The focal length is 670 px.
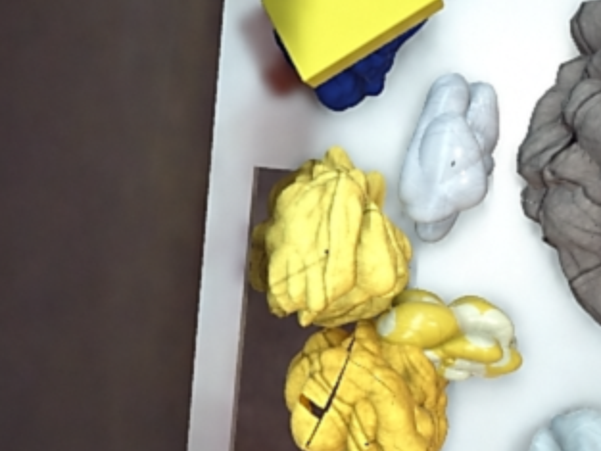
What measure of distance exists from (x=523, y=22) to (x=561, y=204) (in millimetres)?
140

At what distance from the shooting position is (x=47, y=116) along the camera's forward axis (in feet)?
0.805

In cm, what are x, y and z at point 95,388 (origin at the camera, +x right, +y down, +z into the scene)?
(-10.0, 7.9, 32.4)

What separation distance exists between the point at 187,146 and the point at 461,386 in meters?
0.289

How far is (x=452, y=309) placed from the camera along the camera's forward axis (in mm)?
497

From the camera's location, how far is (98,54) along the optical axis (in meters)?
0.285

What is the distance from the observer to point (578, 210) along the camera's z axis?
0.468 metres

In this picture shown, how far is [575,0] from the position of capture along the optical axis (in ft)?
1.618

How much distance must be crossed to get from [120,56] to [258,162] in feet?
0.748

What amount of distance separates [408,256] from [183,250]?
16.7 centimetres

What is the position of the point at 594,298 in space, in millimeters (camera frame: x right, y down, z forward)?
(217, 54, 493)

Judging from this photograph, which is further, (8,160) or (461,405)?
(461,405)

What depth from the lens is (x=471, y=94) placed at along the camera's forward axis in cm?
49.6

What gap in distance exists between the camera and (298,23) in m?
0.431

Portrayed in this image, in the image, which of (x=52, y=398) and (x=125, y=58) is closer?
(x=52, y=398)

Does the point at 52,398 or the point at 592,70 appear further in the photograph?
the point at 592,70

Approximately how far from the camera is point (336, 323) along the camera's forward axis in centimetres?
53.0

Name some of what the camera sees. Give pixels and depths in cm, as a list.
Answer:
- sponge (336,20): 42.3 cm
